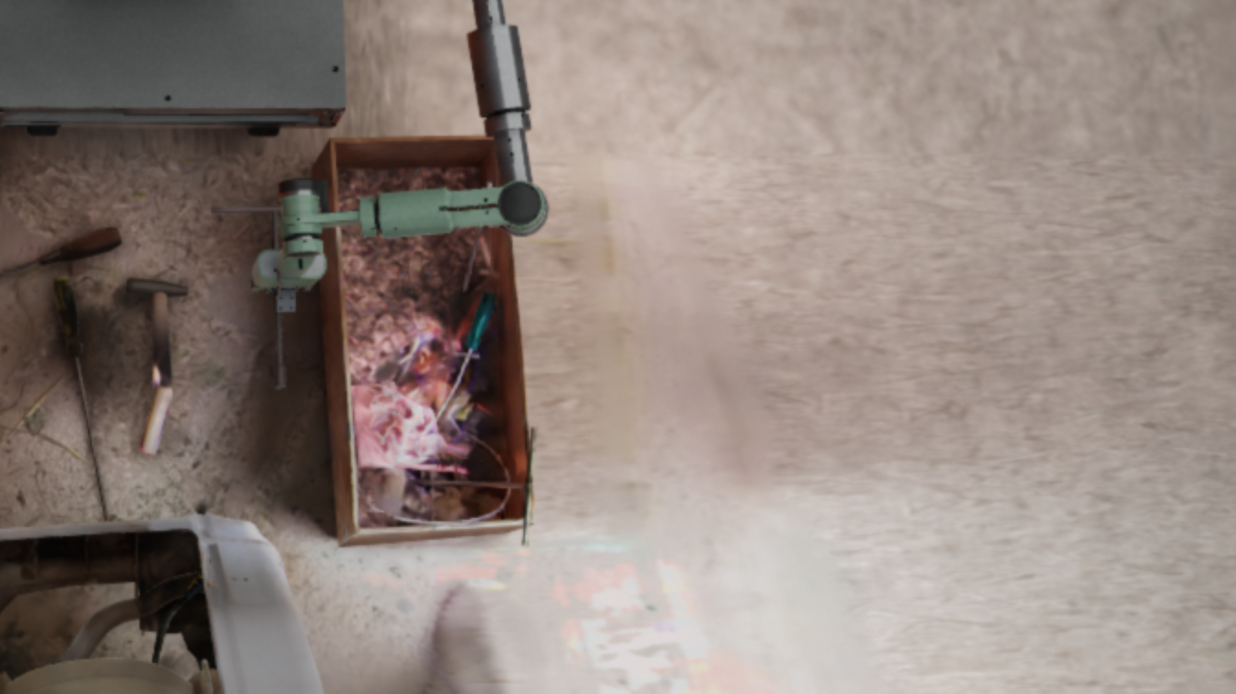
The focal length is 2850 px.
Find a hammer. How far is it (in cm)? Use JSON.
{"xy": [149, 436], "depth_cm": 443.3}
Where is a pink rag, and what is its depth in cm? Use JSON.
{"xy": [406, 445], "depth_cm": 437.6}
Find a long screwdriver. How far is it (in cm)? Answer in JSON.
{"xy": [61, 294], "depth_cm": 444.7}
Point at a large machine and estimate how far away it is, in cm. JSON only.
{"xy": [235, 586], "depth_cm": 397.2}
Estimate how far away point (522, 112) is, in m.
4.00
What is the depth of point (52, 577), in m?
4.13
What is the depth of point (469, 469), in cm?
444.5
